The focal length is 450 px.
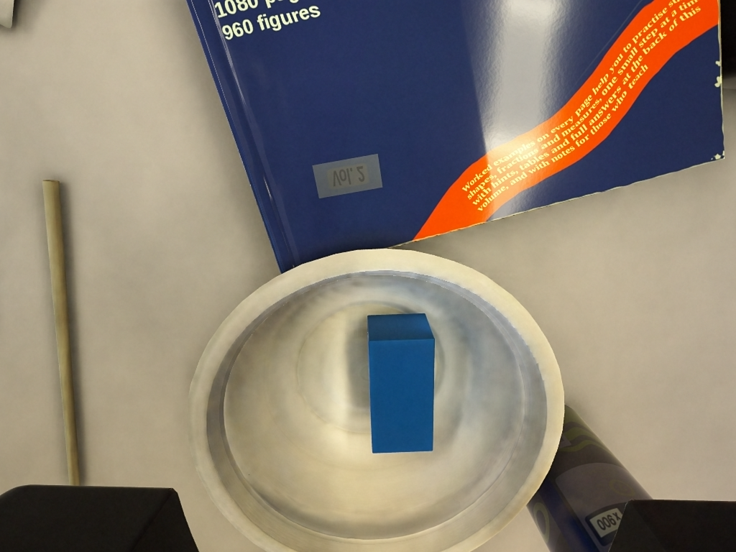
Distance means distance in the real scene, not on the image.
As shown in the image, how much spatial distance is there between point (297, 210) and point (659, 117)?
0.142 m

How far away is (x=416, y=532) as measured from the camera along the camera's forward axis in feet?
0.706

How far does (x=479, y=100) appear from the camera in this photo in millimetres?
166

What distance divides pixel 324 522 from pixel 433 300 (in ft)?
0.393

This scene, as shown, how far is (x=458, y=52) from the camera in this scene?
0.161 metres

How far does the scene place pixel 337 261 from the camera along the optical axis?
0.165 m

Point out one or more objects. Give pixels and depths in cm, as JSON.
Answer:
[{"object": "wooden chopstick", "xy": [71, 433], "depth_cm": 24.0}, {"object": "blue block", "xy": [405, 349], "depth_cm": 20.2}]

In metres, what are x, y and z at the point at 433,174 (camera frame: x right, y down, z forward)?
(0.025, -0.039, 0.174)

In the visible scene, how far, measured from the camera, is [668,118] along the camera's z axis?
0.171 metres

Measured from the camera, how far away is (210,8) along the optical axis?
15.5cm

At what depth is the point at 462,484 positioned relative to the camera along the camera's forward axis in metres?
0.226

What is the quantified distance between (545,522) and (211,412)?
0.152 meters

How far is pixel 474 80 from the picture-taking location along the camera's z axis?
6.46 inches

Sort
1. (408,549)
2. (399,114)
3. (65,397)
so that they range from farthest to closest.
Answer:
(65,397) → (408,549) → (399,114)

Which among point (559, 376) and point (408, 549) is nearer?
point (559, 376)

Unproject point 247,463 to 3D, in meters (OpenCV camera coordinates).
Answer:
(-0.056, 0.088, 0.213)

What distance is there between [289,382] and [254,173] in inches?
4.48

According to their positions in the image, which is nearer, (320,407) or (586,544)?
(586,544)
